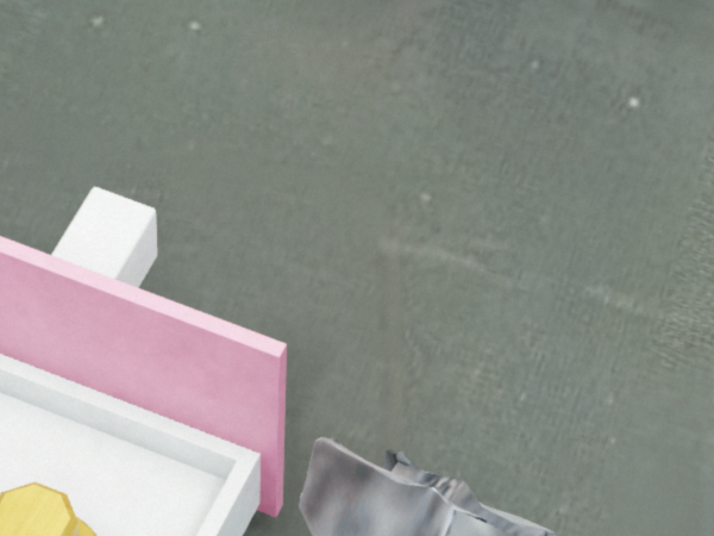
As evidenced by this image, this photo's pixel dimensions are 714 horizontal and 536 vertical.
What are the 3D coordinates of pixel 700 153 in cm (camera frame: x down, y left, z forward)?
(-3.0, -8.9, 82.3)

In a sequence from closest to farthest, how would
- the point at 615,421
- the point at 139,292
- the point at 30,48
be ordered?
1. the point at 139,292
2. the point at 615,421
3. the point at 30,48

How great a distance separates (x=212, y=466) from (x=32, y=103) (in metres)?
0.150

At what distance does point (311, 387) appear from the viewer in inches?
30.56

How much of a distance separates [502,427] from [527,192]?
0.072 m

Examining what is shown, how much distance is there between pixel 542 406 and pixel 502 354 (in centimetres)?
1.8

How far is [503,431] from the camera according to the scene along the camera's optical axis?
77.1 centimetres

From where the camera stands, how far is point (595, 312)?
2.599 ft

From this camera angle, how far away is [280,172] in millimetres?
815

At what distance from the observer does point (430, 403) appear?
0.775 meters

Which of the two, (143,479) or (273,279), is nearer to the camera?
(143,479)

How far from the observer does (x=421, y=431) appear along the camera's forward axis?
0.770m

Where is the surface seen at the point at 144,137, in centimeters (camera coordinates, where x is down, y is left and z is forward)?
(-3.3, 5.5, 82.0)

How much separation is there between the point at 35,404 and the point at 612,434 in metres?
0.143

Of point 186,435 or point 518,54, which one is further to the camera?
point 518,54

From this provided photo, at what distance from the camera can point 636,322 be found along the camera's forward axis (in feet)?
2.595

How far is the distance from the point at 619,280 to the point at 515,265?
0.086ft

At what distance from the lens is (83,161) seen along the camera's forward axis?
0.815 metres

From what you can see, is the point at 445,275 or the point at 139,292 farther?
the point at 445,275

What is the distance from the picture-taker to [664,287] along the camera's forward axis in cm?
79.7

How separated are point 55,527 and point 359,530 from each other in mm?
185

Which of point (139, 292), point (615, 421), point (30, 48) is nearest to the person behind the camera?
point (139, 292)

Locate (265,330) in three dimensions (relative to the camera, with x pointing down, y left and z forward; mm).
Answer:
(15, 22, 786)
